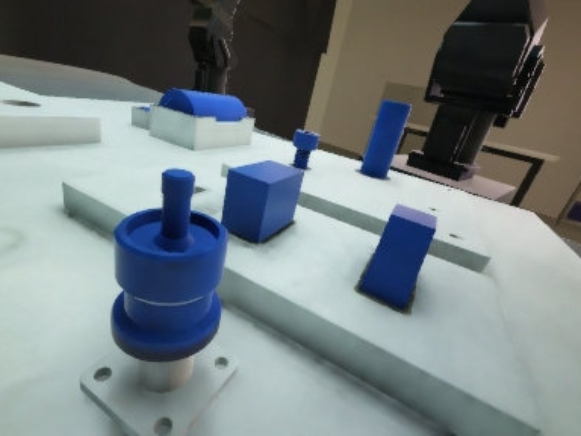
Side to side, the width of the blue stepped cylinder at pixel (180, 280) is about 12 mm.
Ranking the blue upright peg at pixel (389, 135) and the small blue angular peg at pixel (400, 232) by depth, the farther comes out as the blue upright peg.
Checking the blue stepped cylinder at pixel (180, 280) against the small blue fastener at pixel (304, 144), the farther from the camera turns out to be the small blue fastener.
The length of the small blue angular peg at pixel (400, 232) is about 22 mm.
